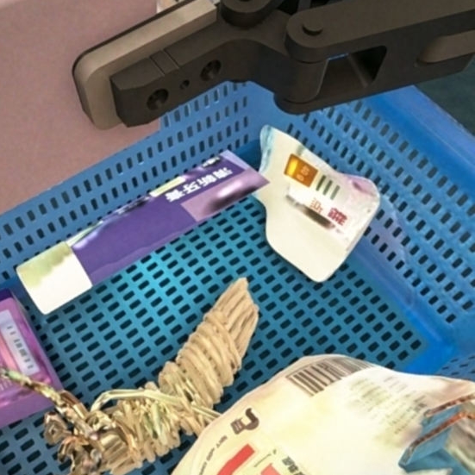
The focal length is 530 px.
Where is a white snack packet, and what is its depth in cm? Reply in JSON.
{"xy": [322, 215], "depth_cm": 33.6}
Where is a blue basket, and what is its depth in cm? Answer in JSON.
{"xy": [458, 167], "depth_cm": 28.9}
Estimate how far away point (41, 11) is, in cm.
10.8
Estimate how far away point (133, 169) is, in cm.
34.2
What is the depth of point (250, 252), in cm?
36.9
